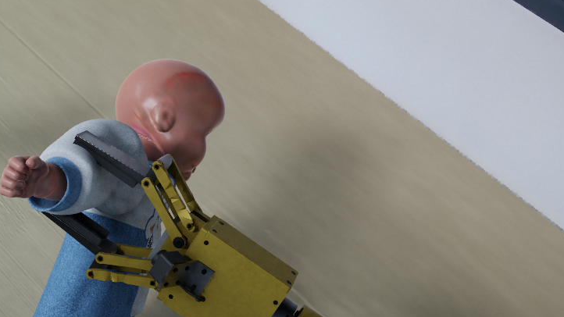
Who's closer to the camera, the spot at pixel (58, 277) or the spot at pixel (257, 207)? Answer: the spot at pixel (58, 277)
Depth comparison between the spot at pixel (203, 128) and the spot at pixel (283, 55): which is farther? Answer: the spot at pixel (283, 55)
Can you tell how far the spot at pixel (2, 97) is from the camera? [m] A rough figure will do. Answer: roughly 1.3 m
